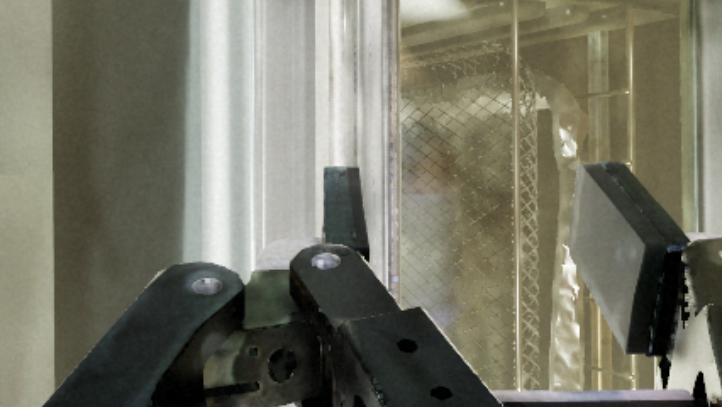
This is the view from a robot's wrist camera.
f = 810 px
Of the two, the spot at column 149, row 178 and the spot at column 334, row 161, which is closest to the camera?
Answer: The spot at column 334, row 161 is closest.
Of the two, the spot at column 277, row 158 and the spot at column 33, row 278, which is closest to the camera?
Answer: The spot at column 277, row 158 is closest.
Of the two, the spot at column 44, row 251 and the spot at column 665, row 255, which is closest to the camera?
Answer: The spot at column 665, row 255 is closest.
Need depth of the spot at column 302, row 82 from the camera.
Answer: 27 centimetres from the camera.
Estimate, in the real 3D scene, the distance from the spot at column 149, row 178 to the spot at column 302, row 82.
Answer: My estimate is 10 centimetres.
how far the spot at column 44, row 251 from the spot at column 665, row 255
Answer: That's roughly 71 centimetres.
